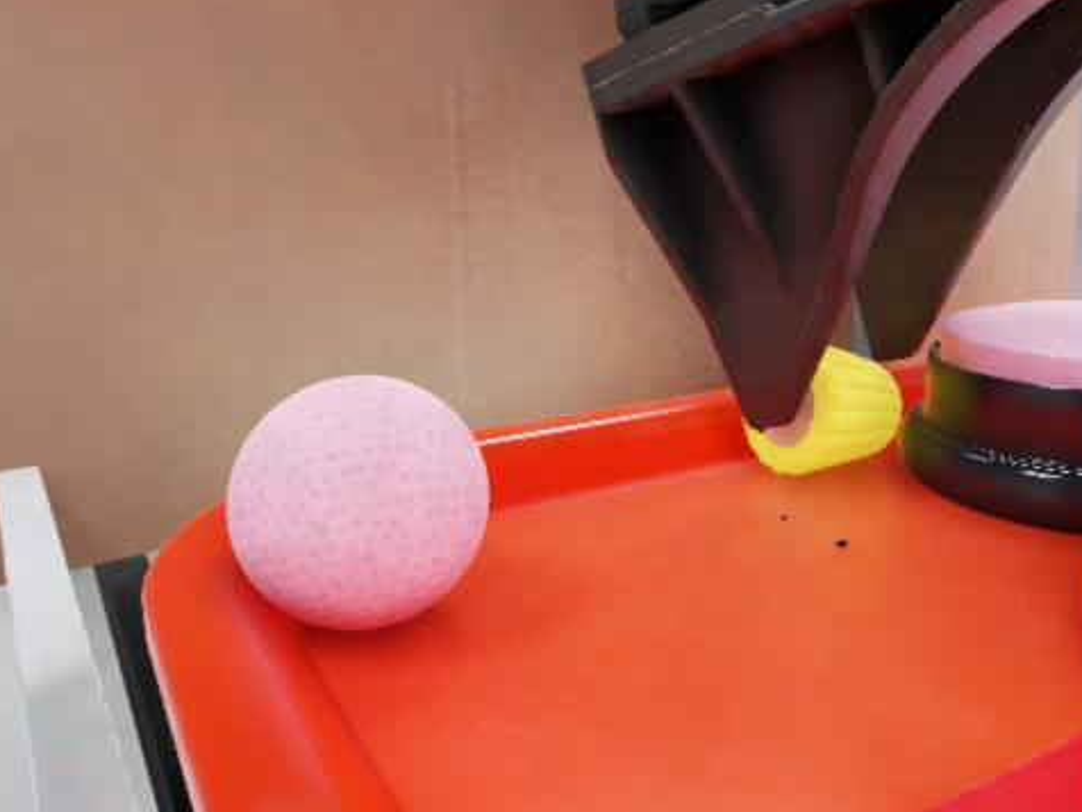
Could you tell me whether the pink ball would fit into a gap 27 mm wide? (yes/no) no
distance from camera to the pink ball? approx. 143 mm
